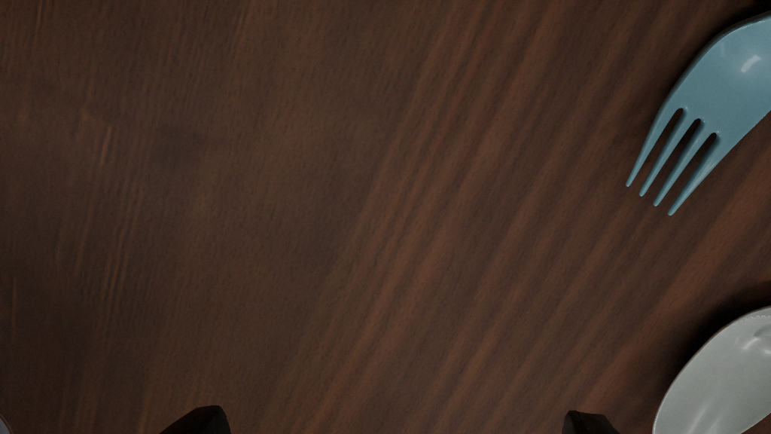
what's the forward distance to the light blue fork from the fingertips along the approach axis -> 11.7 cm
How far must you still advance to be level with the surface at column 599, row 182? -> 12.1 cm
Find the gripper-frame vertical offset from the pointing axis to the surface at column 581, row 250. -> 4.2 cm down
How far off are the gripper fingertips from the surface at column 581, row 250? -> 13.9 cm
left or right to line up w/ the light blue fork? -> Right
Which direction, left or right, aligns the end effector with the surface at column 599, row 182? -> Right
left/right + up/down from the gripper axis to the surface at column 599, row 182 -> 5.4 cm to the right; 2.0 cm down
